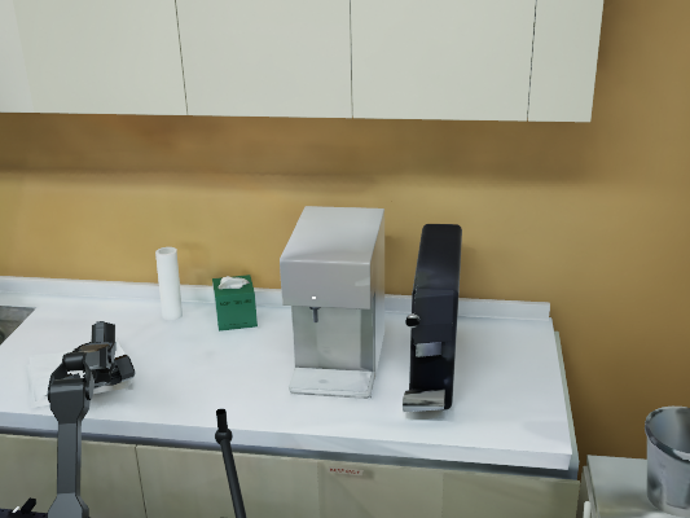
In this picture, how far from the camera is the green tissue box at (229, 297)?
A) 1.47 metres
B) 3.91 metres
C) 2.40 metres
D) 0.90 metres
Answer: C
Could you estimate how far the spot at pixel (95, 172) is from the camera?
A) 5.92 metres
B) 2.47 metres
C) 3.83 metres
Answer: B
In this photo, does the spot at pixel (435, 268) lie less than 4.2 metres from the point the shot was taken from?
A) No
B) Yes
Answer: B
What's the depth to the grey bin at (676, 472)?
A) 1.24 metres
B) 0.52 metres
C) 0.81 metres
D) 1.92 metres
Answer: D
Which is nearer to us in this shot, the white paper roll at (171, 293) or the black coffee machine at (444, 279)?
A) the white paper roll
B) the black coffee machine
Answer: B
Find the distance between the drip tray at (328, 381) and the camera.
A) 1.17 metres
B) 3.96 metres
C) 2.15 metres
Answer: C
